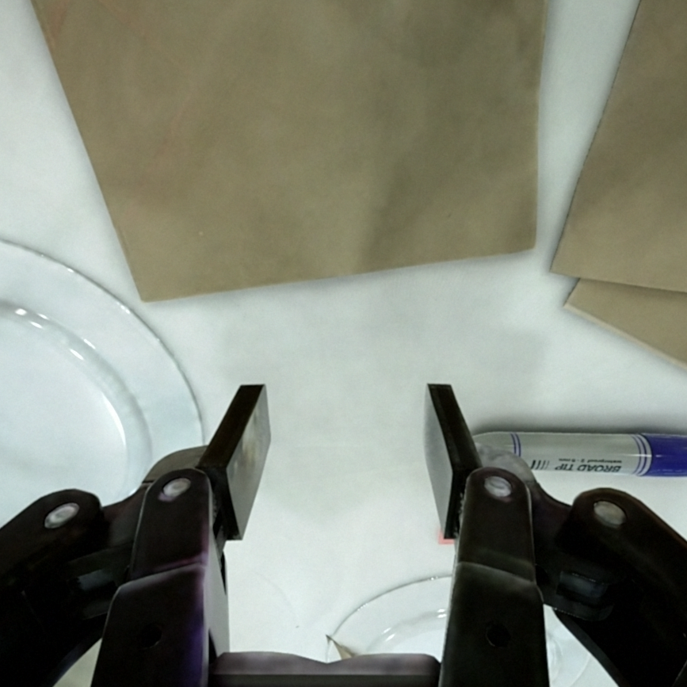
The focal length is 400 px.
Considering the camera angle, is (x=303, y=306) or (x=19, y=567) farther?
(x=303, y=306)

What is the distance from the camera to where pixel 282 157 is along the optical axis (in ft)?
0.484

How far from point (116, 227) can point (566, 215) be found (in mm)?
180

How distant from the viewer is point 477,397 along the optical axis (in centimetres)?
19.3

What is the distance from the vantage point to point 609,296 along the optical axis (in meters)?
0.166

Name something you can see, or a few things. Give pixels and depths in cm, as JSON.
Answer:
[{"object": "marker", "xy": [540, 456], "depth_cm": 18.6}, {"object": "brown napkin", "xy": [333, 94], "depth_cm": 13.8}]

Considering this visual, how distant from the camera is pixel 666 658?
0.065 metres

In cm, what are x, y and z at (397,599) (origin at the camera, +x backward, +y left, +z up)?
(-25.5, -3.5, -16.3)

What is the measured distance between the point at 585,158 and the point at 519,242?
0.037 m

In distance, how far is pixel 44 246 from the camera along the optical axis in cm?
16.8

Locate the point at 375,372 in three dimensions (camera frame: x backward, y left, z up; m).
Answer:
(-0.188, -0.015, -0.013)

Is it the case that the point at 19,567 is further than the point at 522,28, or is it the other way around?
the point at 522,28

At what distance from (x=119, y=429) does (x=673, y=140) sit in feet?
0.854

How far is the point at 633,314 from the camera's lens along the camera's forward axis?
169mm

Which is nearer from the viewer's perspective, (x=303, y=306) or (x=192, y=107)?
(x=192, y=107)

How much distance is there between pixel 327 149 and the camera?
0.146 metres

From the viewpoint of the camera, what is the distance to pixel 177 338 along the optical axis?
0.603ft

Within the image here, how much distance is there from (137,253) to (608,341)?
0.686 ft
